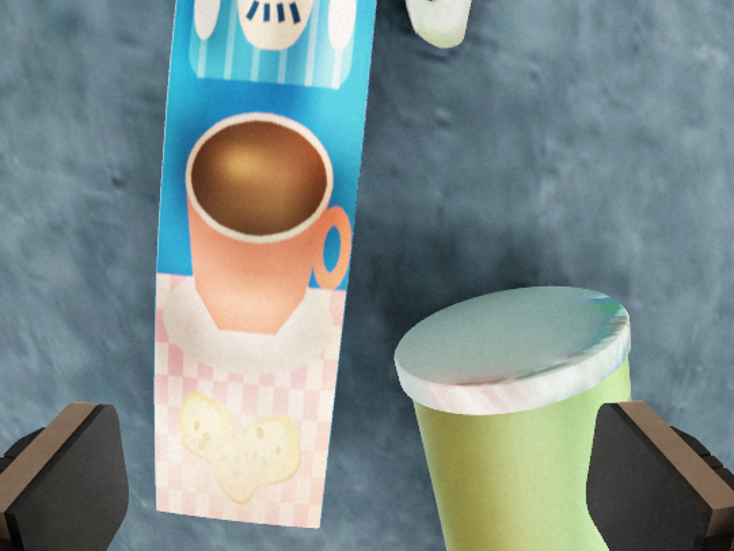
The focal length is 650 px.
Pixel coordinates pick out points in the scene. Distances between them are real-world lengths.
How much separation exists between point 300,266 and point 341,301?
1.5 cm

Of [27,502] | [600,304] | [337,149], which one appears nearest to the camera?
[27,502]

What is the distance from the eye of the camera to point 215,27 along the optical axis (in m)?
0.15

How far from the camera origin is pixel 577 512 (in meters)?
0.17

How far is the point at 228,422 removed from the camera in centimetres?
18.1

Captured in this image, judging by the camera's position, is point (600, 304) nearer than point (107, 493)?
No

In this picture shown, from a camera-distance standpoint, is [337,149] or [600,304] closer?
[337,149]

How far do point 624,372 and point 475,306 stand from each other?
5.9 cm

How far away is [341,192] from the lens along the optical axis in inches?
6.53

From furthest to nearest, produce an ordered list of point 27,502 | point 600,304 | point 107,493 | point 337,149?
point 600,304, point 337,149, point 107,493, point 27,502

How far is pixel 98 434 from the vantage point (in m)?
0.09

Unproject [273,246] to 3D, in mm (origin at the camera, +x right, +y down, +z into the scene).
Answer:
(-24, -8, 168)

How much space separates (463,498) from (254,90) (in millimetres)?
128

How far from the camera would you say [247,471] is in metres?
0.19

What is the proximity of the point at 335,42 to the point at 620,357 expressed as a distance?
11.2 cm

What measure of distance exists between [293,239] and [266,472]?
0.234 feet

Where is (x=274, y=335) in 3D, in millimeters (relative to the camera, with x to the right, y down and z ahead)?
(-25, 16, 175)

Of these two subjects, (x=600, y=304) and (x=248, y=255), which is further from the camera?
(x=600, y=304)

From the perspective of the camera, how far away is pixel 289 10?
0.503 feet

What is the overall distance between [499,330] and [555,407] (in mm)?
37

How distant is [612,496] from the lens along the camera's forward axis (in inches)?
3.75

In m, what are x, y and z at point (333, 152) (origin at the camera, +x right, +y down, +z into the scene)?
(-0.009, -0.031, 0.163)

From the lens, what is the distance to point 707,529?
68 millimetres
